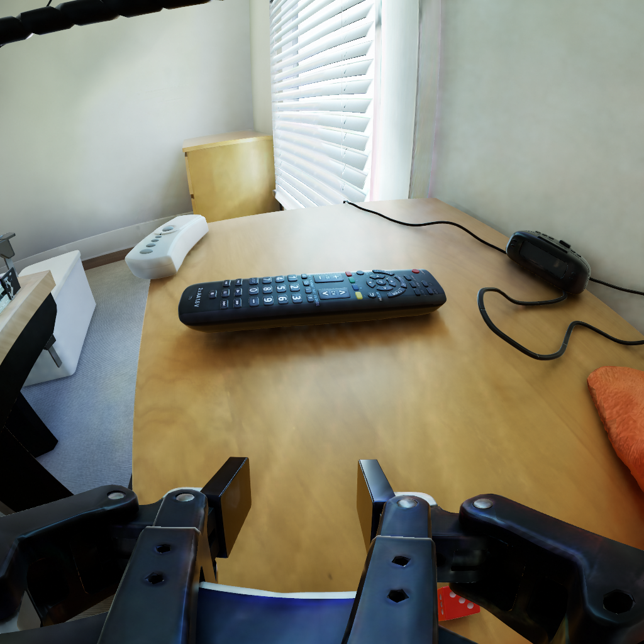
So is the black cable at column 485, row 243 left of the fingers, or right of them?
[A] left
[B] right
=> [B]
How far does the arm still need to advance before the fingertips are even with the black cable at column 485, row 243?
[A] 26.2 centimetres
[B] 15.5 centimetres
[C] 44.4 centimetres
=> [A]
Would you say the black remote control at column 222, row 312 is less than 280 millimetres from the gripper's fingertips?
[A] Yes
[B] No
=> [A]
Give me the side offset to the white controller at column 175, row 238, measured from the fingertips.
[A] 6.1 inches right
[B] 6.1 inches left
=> [B]
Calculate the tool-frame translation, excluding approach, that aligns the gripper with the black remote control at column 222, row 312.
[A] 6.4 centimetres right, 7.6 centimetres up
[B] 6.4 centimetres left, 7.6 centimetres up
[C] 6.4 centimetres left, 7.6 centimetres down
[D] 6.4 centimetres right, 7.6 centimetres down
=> [B]
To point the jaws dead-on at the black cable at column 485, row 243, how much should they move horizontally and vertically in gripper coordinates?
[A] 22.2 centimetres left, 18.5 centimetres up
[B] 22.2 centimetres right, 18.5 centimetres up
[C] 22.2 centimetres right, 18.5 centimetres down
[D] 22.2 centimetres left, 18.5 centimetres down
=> [B]
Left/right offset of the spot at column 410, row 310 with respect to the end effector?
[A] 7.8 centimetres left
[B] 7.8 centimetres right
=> [B]
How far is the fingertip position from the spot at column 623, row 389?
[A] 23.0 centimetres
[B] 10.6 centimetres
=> [A]
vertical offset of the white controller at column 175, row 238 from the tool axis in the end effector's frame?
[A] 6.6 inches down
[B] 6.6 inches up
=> [B]
